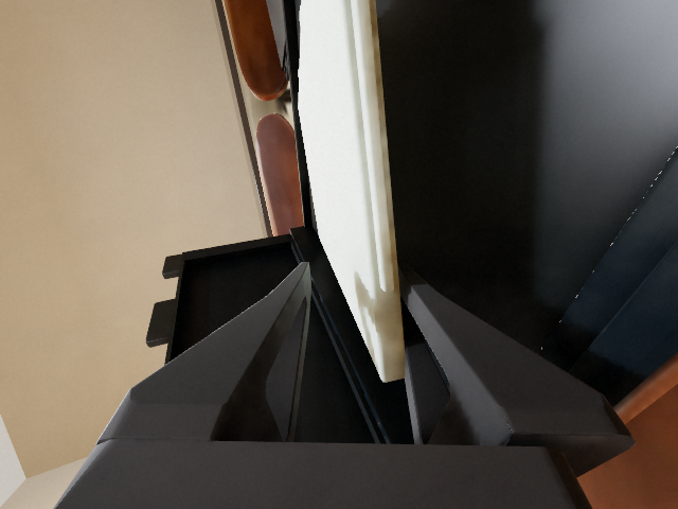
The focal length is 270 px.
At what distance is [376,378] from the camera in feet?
0.733

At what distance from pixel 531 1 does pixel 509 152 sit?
0.136 ft

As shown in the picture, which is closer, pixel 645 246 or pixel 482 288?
pixel 645 246

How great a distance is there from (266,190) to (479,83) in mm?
689

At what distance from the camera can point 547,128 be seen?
0.083 metres

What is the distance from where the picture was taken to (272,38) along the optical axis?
626mm

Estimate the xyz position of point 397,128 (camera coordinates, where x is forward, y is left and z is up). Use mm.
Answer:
(151, -33, 70)

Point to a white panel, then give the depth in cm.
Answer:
(353, 129), 7.8 cm

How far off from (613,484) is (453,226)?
0.199 m

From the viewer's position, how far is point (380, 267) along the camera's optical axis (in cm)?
8.6

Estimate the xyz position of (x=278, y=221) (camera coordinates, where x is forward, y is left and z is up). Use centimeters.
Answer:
(74.1, 16.6, 9.1)

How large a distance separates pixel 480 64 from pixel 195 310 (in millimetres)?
334

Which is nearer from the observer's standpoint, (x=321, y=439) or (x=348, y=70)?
(x=348, y=70)

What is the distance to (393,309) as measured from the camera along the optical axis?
9.3 cm

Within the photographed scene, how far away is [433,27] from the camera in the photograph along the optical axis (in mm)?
114

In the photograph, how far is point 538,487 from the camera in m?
0.035

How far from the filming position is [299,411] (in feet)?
0.731

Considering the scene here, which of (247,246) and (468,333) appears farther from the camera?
(247,246)
